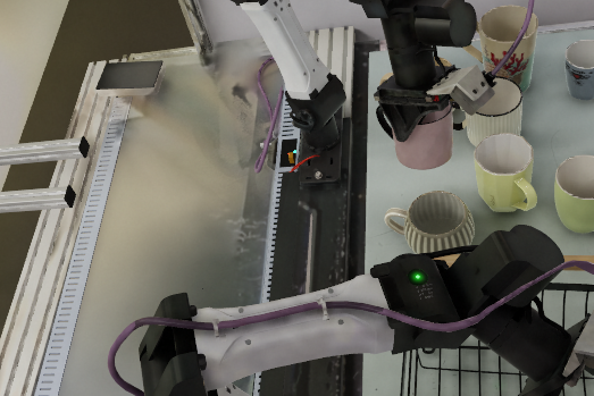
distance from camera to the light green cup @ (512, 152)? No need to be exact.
1.2m
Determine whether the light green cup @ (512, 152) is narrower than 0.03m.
no
